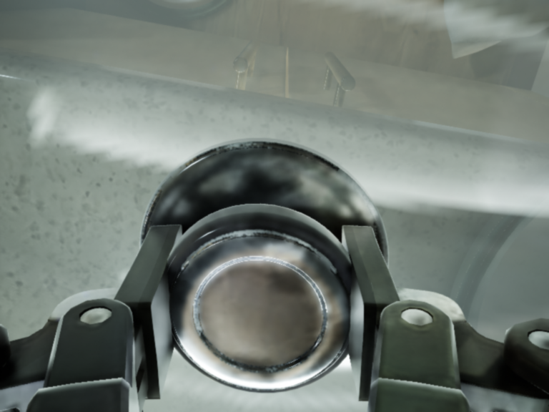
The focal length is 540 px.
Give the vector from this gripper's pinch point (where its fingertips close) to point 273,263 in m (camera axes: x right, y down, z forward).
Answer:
(0.003, -0.002, -0.026)

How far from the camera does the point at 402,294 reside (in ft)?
0.349

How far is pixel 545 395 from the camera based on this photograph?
8.0 centimetres

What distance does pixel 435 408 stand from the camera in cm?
6.3

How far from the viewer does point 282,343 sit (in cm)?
11.6

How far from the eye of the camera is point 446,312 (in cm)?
9.9

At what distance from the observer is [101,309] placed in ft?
0.297

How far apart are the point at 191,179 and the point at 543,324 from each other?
0.079 metres

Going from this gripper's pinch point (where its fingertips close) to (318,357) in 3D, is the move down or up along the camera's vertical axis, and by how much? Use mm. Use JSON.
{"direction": "down", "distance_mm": 19}

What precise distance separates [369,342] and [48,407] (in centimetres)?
5.6

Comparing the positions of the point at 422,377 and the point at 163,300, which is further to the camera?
the point at 163,300

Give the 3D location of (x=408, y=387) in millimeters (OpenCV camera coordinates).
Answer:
(17, 22, 67)

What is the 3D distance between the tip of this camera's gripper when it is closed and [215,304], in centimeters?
2.6

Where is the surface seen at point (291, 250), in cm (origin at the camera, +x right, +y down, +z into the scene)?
(0.3, 0.9, 10.7)

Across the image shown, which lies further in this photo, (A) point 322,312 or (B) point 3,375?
(A) point 322,312

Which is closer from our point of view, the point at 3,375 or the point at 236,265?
the point at 3,375

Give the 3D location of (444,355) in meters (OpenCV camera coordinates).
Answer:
(0.025, 0.022, 0.079)

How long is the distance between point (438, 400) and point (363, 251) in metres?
0.053

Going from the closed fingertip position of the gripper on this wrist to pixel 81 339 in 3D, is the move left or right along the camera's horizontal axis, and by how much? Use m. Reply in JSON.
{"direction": "left", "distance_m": 0.026}

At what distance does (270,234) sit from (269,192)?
2.2 cm

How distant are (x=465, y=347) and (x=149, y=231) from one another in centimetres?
7.3

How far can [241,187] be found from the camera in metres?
0.127

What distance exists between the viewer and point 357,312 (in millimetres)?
105

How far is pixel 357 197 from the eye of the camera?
12.8 cm
